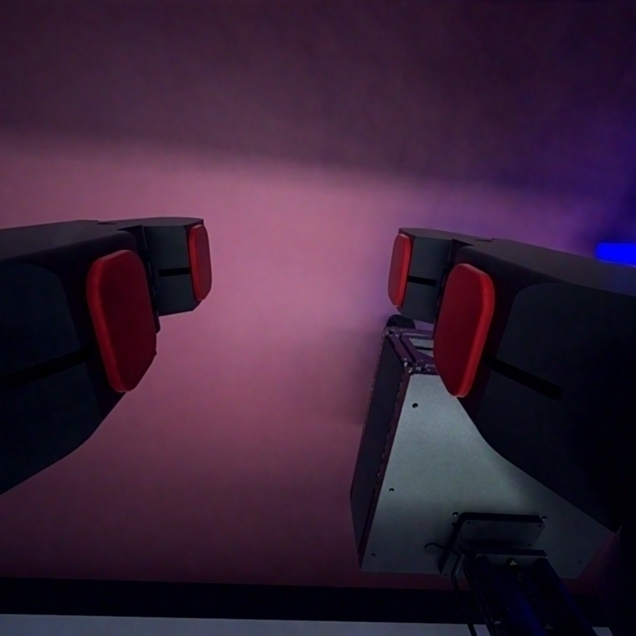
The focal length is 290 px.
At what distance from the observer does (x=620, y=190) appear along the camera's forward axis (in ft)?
2.46

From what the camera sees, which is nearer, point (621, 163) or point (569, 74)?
point (569, 74)

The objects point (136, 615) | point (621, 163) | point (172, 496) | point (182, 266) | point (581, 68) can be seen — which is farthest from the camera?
point (136, 615)

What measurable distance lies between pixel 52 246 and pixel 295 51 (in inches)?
31.42

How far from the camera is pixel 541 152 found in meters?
0.71

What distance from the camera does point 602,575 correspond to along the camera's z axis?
1.73 inches

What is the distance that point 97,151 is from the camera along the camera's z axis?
2.260 ft

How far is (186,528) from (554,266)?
1542 millimetres

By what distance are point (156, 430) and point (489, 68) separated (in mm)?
1374

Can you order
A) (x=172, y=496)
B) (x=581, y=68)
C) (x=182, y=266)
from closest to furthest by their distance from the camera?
(x=182, y=266)
(x=581, y=68)
(x=172, y=496)

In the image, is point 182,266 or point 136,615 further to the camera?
point 136,615

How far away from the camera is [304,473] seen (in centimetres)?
109.5

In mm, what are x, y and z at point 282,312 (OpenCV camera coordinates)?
(-102, -17, 851)

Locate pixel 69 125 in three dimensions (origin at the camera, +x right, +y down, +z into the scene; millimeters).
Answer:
(-569, -441, 668)

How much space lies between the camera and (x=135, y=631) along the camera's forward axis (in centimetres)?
117.2

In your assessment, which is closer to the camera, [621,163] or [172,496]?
[621,163]

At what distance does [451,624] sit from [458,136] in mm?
1902

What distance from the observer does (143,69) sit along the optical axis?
0.63 meters

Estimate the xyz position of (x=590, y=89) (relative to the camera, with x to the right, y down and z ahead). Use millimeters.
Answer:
(624, -523, 667)

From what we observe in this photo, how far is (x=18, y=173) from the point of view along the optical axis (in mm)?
702

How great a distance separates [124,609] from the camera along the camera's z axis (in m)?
1.23

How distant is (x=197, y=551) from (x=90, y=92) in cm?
162.0

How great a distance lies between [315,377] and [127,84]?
868 millimetres
